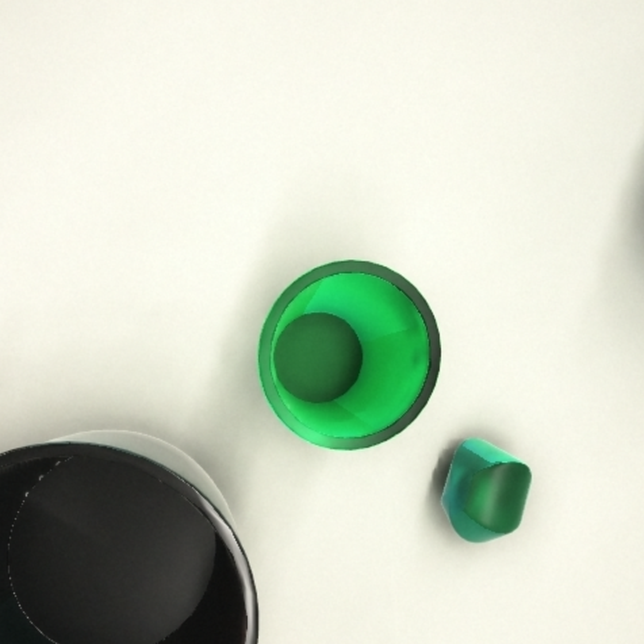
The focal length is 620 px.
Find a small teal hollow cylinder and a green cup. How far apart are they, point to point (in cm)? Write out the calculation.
Small teal hollow cylinder: pixel (483, 482), depth ≈ 25.2 cm
Green cup: pixel (361, 393), depth ≈ 25.8 cm
Gap across the image ≈ 6.1 cm
Depth gap = 25.8 - 25.2 = 0.6 cm
Distance = √(gap across the image² + depth gap²) = √(6.1² + 0.6²) = 6.1 cm
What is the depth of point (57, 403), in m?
0.265
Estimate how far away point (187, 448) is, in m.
0.270
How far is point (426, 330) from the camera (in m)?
0.203
